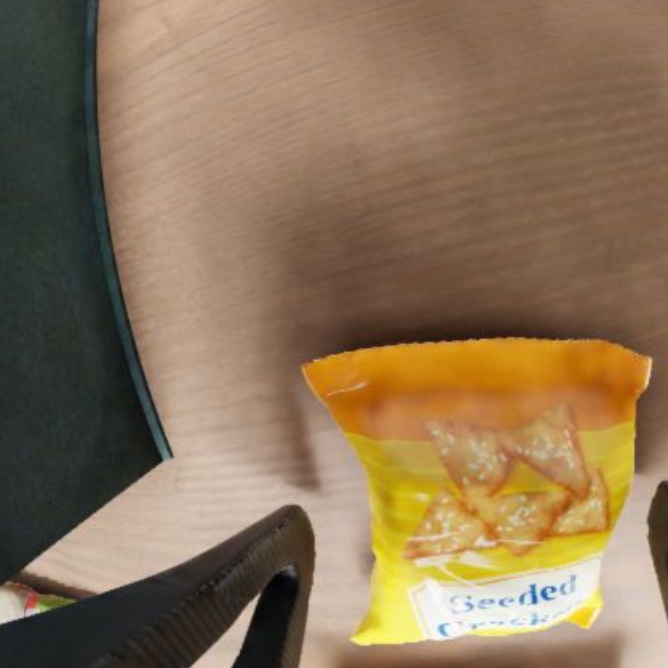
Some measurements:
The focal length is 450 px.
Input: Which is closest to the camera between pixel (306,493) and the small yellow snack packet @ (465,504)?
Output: That would be the small yellow snack packet @ (465,504).
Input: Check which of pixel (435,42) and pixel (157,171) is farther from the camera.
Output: Pixel (157,171) is the farther one.
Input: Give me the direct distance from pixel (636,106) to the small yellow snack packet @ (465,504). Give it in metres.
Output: Roughly 0.090 meters in a straight line.
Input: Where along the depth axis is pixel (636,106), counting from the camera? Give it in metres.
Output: Somewhere near 0.071 meters.
